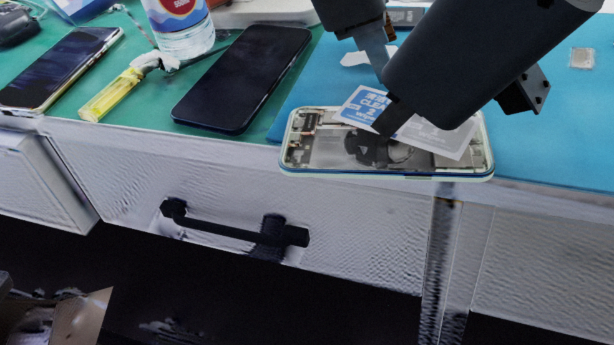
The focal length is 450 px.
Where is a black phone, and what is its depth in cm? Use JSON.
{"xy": [251, 75], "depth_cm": 42.3}
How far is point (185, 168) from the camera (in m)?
0.42
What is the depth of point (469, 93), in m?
0.19
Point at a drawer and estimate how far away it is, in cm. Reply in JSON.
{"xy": [331, 222], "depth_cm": 40.1}
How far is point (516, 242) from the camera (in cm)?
33.7
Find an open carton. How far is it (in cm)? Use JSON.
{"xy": [73, 317], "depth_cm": 94.5}
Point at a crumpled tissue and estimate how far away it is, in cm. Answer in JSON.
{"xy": [147, 64], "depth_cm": 44.9}
